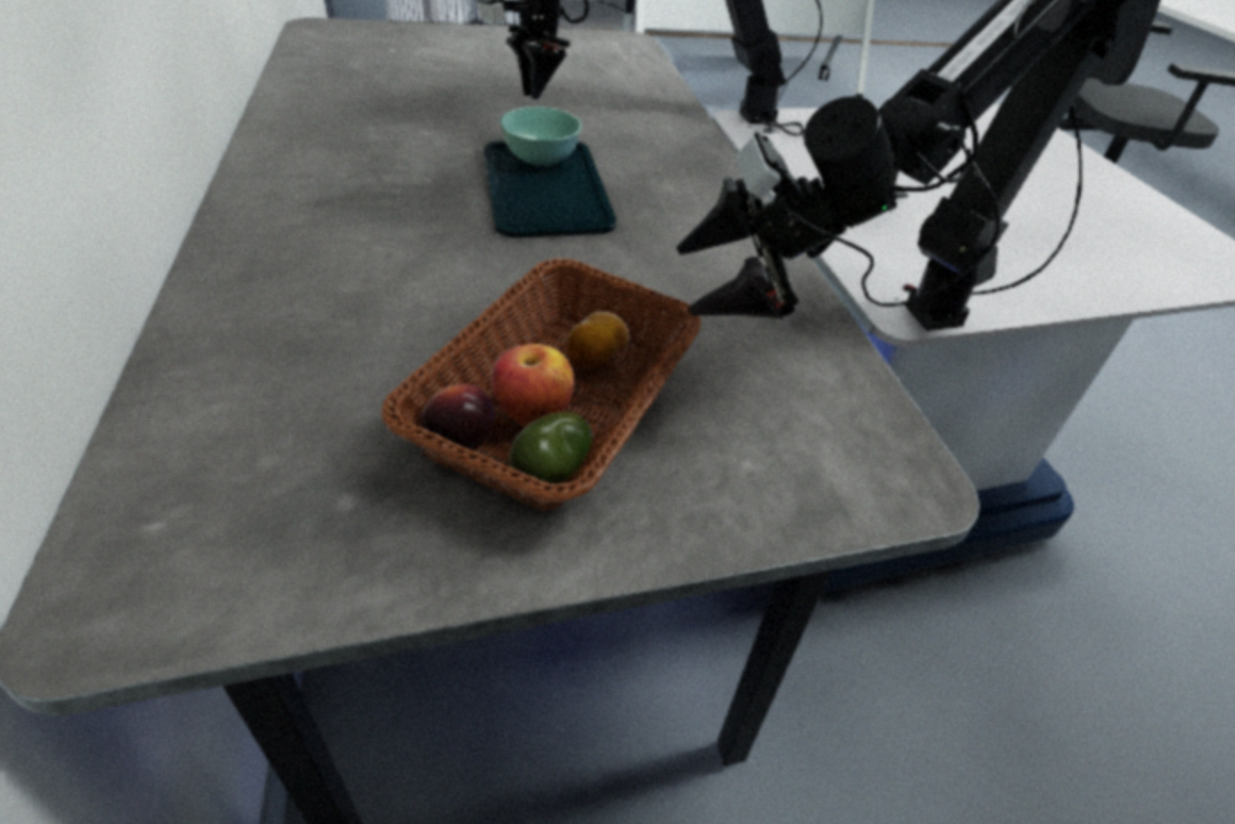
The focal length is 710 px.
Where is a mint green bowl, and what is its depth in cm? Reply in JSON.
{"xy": [535, 142], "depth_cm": 102.8}
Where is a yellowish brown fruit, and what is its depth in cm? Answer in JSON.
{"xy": [583, 339], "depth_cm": 70.6}
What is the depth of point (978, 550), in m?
1.465
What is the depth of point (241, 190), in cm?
94.6
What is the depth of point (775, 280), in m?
0.614
